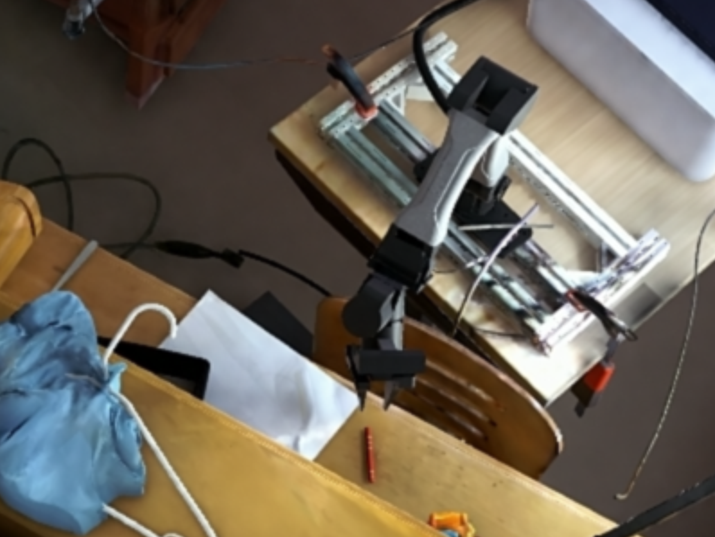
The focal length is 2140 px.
How much distance separates the camera from point (158, 518) in meters? Roughly is fine. Reply in plain English.
Answer:
Point (158, 518) has a depth from the camera of 2.5 m.
Does the blue cloth at (51, 444) lie beyond 1 m of the camera?
Answer:
Yes.
7.1 m — is point (455, 31) closer than that to the camera?
Answer:
Yes.
